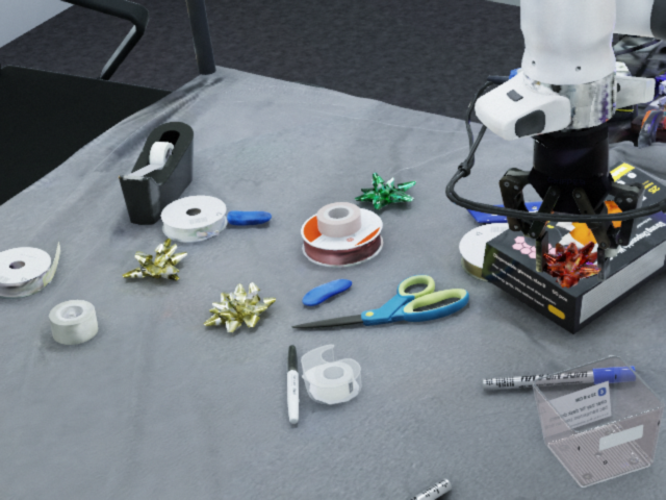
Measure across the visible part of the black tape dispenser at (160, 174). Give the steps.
Actual span ≈ 7.3 cm
Edge pixels: (138, 158), (184, 191)
Span in the image = √((184 − 138)² + (191 − 158)²) = 57 px
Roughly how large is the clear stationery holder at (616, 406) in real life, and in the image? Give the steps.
Actual span ≈ 11.9 cm
Edge pixels: (585, 363), (621, 475)
Span in the image = √((621 − 585)² + (475 − 363)²) = 118 px
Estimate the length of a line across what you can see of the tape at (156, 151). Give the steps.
Actual span ≈ 3.3 cm
Edge pixels: (152, 164), (166, 142)
Span in the image = √((166 − 152)² + (164 − 142)²) = 26 px
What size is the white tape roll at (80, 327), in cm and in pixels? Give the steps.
Actual span ≈ 5.1 cm
Edge pixels: (51, 326), (95, 317)
Span in the image = √((95 − 51)² + (326 − 317)²) = 45 px
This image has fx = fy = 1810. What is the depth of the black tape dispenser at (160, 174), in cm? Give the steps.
Distance = focal length × actual span ÷ span in the image = 1810 × 7.3 ÷ 57 = 231.8 cm
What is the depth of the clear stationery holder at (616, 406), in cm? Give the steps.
Distance = focal length × actual span ÷ span in the image = 1810 × 11.9 ÷ 118 = 182.5 cm
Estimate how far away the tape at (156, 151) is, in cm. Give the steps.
Distance = focal length × actual span ÷ span in the image = 1810 × 3.3 ÷ 26 = 229.7 cm
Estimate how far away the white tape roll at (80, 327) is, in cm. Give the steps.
Distance = focal length × actual span ÷ span in the image = 1810 × 5.1 ÷ 45 = 205.1 cm
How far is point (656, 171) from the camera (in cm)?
226.7
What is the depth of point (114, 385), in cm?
199.6
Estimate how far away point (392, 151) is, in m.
2.399
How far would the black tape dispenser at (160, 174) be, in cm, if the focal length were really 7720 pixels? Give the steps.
Distance = focal length × actual span ÷ span in the image = 7720 × 7.3 ÷ 57 = 988.7 cm
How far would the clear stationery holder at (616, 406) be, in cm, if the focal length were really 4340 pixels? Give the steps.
Distance = focal length × actual span ÷ span in the image = 4340 × 11.9 ÷ 118 = 437.7 cm
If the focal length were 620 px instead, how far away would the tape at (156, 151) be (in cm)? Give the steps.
Distance = focal length × actual span ÷ span in the image = 620 × 3.3 ÷ 26 = 78.7 cm
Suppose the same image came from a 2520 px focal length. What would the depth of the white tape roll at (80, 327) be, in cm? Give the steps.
Distance = focal length × actual span ÷ span in the image = 2520 × 5.1 ÷ 45 = 285.6 cm
